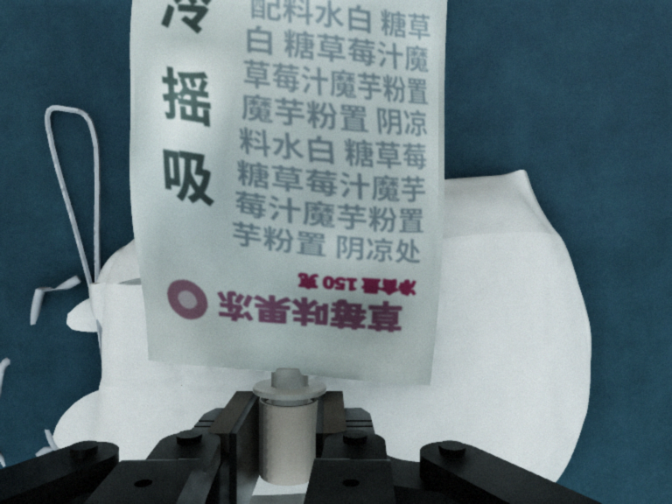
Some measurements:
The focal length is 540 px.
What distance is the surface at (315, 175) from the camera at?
Maybe 131 millimetres.
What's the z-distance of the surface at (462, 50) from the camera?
I'd estimate 228 millimetres.
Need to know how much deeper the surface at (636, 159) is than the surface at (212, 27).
Just about 101 millimetres.
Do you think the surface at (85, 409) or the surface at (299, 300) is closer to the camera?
The surface at (299, 300).
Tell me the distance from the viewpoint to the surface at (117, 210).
The surface at (117, 210) sits about 235 millimetres away.
